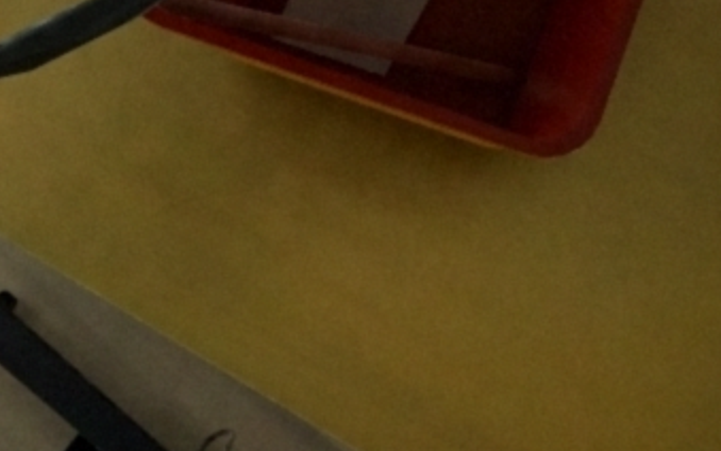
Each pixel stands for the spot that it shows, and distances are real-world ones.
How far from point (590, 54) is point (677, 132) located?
0.092 m

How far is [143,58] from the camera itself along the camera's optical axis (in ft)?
1.119

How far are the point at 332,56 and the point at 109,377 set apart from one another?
102.9 centimetres

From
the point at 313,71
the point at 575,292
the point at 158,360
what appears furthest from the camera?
the point at 158,360

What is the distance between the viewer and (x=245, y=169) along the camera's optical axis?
0.339 m

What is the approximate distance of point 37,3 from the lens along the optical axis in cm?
34.3

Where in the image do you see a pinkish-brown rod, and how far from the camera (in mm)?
(241, 18), 264 mm

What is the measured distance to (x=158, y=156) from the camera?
0.340 meters

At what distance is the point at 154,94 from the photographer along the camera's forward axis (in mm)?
341

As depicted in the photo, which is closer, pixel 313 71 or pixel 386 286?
pixel 313 71

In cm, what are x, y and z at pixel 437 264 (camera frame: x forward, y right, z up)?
(33.6, 2.6, -1.3)

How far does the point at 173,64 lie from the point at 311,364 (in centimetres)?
11.9

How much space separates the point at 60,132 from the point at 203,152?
2.11 inches

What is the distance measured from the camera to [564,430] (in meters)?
0.333

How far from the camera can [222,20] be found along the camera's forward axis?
10.30 inches

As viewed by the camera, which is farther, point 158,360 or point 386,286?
point 158,360

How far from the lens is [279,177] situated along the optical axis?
33.9 cm

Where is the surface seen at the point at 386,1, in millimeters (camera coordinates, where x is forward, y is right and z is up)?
(335, 9, 80)
